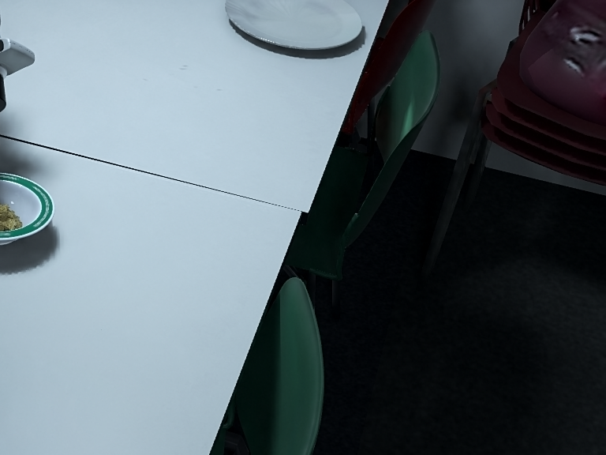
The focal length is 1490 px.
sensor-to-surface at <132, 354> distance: 6.5 feet
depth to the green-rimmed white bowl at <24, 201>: 7.1 feet
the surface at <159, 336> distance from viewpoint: 6.6 feet
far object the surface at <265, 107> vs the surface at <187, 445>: The surface at <265, 107>
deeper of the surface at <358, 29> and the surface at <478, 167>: The surface at <478, 167>
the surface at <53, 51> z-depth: 8.5 feet
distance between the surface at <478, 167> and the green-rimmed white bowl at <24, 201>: 5.6 feet
